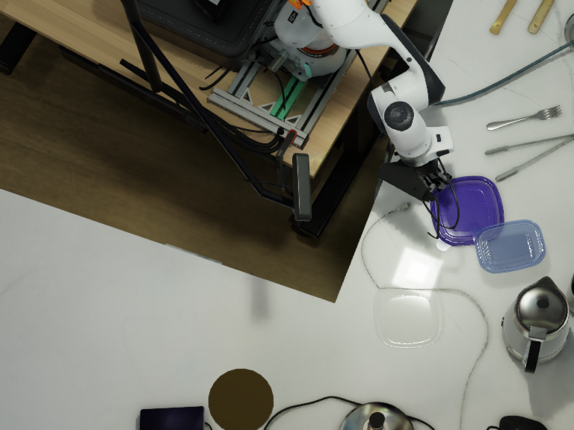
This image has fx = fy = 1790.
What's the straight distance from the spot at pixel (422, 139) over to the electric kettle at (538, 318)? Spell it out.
Forty-eight centimetres
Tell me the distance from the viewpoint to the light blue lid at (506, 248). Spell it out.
Four hundred twenty-seven centimetres
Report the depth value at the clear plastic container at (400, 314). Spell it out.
Four hundred thirty-one centimetres
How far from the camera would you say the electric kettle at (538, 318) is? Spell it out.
Four hundred five centimetres
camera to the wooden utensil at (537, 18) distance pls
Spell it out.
Four hundred forty-nine centimetres
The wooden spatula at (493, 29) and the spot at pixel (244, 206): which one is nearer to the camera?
The wooden spatula at (493, 29)
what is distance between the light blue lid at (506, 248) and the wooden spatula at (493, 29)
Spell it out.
Fifty-nine centimetres
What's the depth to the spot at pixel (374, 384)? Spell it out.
Four hundred twenty-seven centimetres
